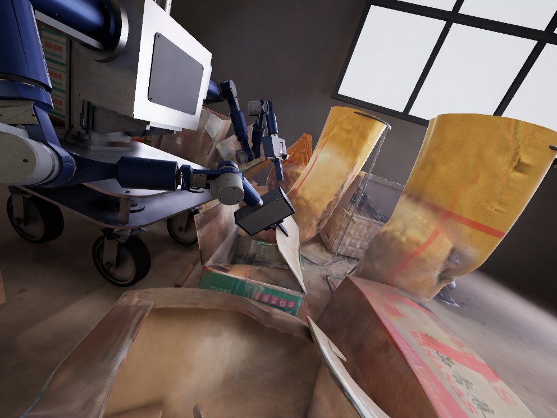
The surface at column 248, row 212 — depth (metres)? 0.556 metres
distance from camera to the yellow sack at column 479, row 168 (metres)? 0.578 metres
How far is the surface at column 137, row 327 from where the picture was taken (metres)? 0.260 metres
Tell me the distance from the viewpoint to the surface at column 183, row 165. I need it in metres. 0.396 metres
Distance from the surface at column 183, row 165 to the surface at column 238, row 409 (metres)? 0.523 metres
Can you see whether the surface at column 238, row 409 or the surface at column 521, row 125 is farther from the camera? the surface at column 521, row 125
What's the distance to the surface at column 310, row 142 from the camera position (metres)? 1.507 metres
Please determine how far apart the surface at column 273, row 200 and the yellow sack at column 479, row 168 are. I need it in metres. 0.590 metres
